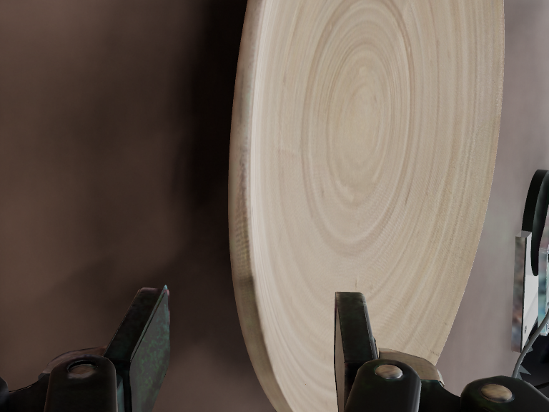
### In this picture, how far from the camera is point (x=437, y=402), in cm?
11.7

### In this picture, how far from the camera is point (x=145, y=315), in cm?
14.4

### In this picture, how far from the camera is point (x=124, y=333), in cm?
13.6

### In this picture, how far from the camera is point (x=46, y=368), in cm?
12.8

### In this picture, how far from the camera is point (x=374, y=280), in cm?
34.4

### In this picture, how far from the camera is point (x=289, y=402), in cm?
21.9

